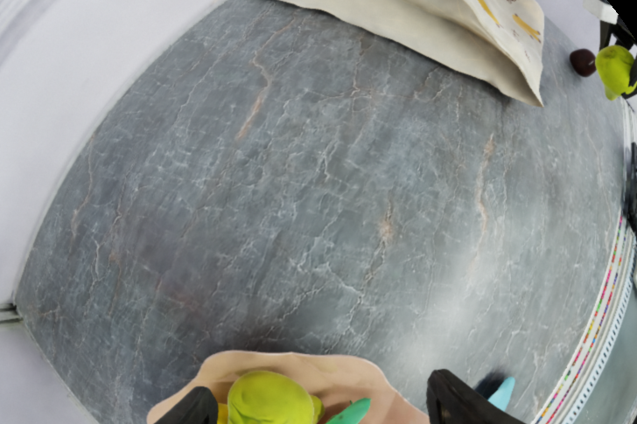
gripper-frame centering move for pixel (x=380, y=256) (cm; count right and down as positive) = (6.3, 1.1)
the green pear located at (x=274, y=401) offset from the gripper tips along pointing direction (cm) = 4.5
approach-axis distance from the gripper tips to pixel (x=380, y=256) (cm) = 15.7
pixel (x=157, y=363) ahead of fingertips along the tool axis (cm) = 11.5
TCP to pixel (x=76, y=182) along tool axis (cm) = 20.6
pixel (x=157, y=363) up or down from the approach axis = down
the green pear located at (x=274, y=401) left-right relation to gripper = left
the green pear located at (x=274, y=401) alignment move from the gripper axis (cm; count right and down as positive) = (-2.5, 6.4)
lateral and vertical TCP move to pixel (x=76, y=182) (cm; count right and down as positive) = (-29.7, -6.9)
